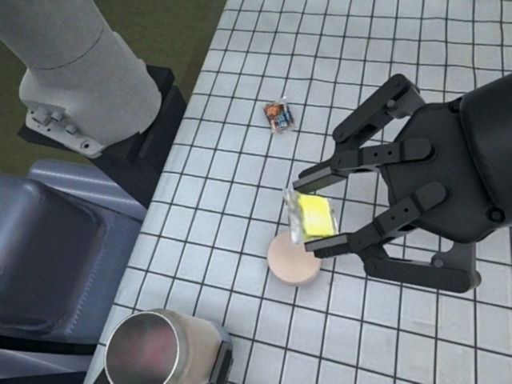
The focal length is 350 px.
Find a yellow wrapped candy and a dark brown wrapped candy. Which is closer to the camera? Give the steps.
Yellow wrapped candy: at (301, 222), depth ≈ 25.9 cm
Dark brown wrapped candy: at (282, 115), depth ≈ 50.5 cm
Compare the depths: 25.9 < 50.5
Answer: yellow wrapped candy
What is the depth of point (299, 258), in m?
0.398
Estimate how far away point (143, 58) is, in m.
1.644
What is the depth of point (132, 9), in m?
1.810
